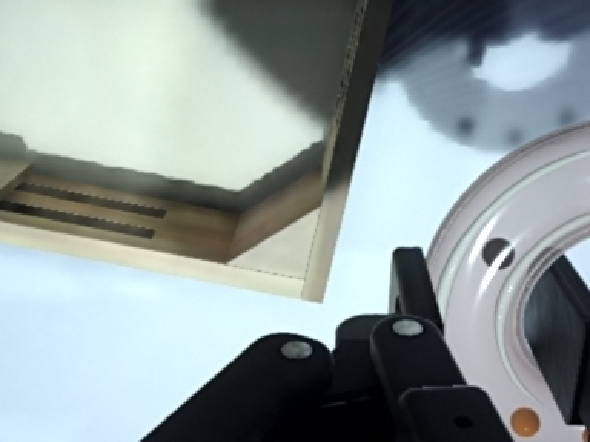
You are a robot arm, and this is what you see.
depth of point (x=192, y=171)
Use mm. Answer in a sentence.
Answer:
Measured from the camera, point (x=192, y=171) is 300 mm away.
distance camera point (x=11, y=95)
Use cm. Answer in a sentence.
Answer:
Point (x=11, y=95) lies at roughly 29.2 cm from the camera.
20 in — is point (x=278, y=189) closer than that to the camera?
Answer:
yes
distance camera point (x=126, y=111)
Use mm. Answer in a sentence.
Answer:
From the lens, point (x=126, y=111) is about 292 mm away.
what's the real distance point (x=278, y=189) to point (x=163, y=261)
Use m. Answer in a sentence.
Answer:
Measured in 3D, the distance from point (x=278, y=189) to point (x=163, y=261) is 0.062 m.
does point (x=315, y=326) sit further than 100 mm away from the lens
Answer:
yes
